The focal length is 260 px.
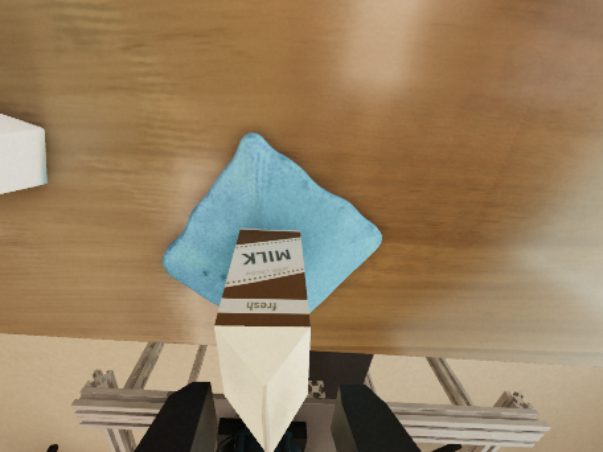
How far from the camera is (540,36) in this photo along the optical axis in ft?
0.464

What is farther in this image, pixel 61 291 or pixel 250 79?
pixel 61 291

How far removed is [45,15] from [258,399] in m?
0.188

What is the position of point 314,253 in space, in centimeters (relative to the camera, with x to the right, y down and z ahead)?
(0.6, 1.8, 17.0)

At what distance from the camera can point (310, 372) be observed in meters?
0.600

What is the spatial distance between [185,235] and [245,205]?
1.70 inches

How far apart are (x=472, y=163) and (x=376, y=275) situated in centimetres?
9.0

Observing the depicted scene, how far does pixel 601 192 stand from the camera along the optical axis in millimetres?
180

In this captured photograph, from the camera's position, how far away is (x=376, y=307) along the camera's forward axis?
0.674 ft

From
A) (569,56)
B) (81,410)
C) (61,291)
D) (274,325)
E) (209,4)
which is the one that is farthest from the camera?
(81,410)

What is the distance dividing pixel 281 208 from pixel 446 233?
0.111m

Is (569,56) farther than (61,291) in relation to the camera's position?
No

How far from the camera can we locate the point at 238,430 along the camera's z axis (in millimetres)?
236

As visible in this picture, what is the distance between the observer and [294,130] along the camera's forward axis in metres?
0.147

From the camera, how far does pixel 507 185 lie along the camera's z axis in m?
0.173

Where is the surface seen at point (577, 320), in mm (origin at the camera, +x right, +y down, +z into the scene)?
(215, 76, 227)

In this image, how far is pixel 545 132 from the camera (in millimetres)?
161
